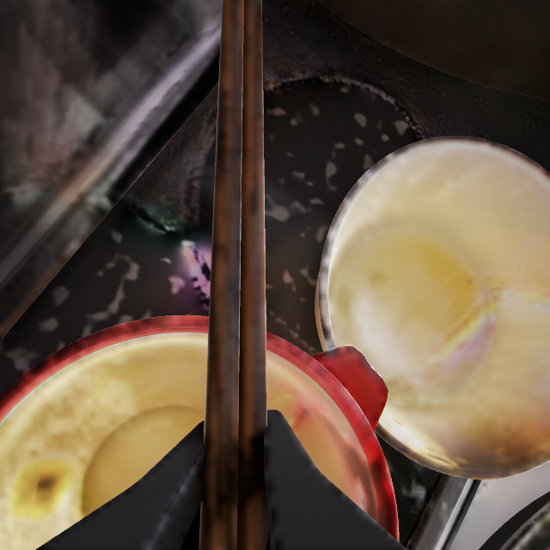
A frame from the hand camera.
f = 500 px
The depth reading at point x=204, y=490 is 9 cm.
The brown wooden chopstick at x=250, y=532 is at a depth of 9 cm.
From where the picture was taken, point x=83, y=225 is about 18 cm away.
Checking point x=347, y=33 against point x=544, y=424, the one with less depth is point x=544, y=424.
